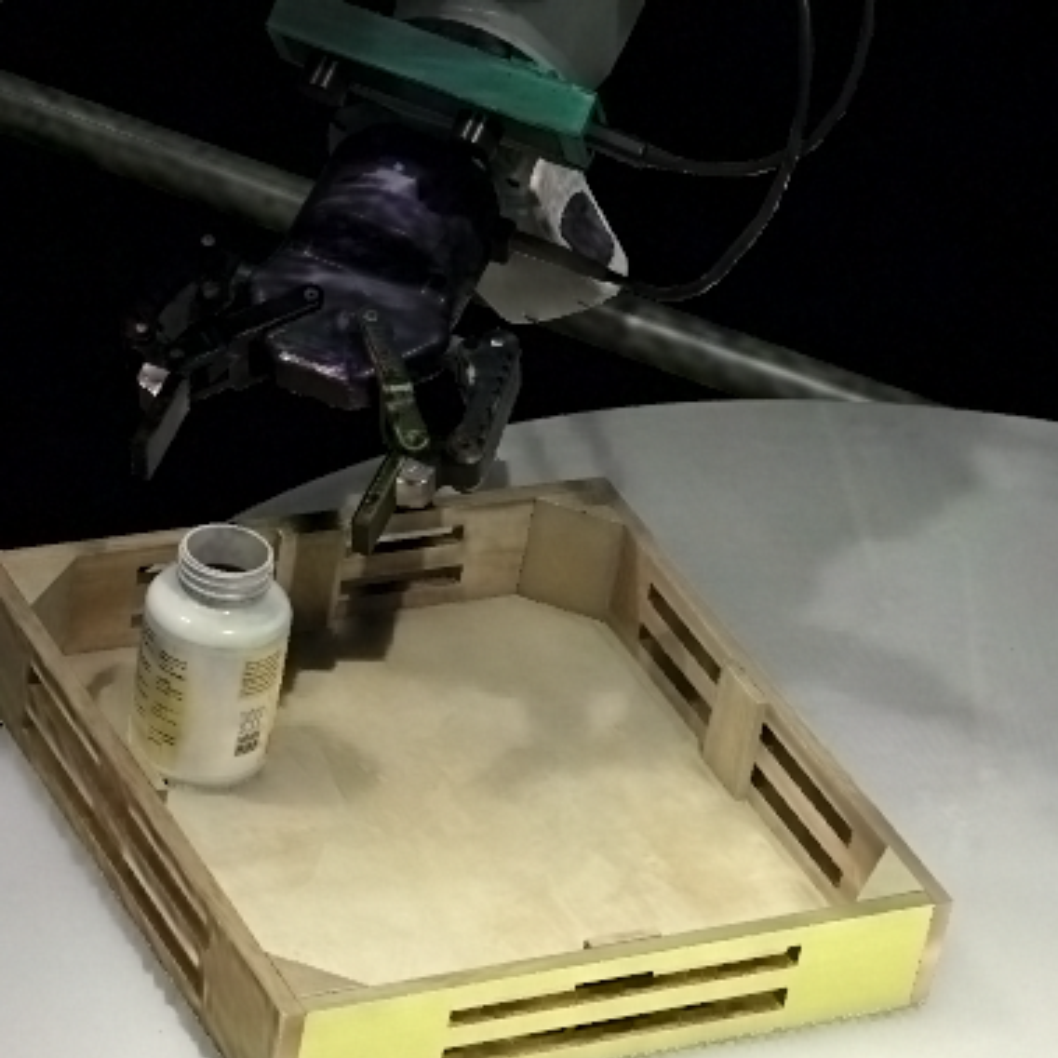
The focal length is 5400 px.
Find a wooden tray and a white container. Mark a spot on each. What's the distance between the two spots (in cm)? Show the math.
Wooden tray: at (520, 707), depth ≈ 218.7 cm
White container: at (210, 738), depth ≈ 208.1 cm
Offset in the image plane ≈ 11.3 cm
Depth offset = 218.7 − 208.1 = 10.6 cm
Straight-line distance = √(offset in the image plane² + depth offset²) = √(11.3² + 10.6²) = 15.5 cm
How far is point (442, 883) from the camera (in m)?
2.081
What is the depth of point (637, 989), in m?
2.002
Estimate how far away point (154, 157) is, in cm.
284.7
